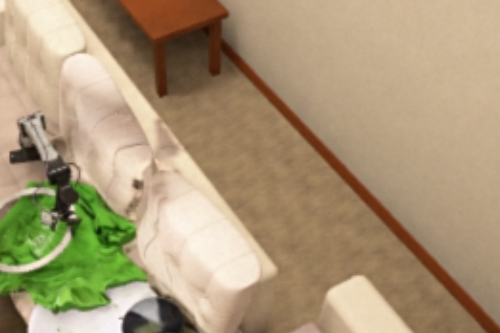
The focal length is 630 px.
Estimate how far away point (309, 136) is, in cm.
333.7
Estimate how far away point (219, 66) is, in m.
3.648
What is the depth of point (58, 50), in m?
2.593
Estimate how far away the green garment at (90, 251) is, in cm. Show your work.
Real size ≈ 46.3 cm
Endpoints: (44, 306), (121, 216)
Size in the image = √((121 − 44)² + (306 − 216)²) = 118 px
Depth = focal length × real size ÷ size in the image = 630 × 46.3 ÷ 118 = 247.2 cm
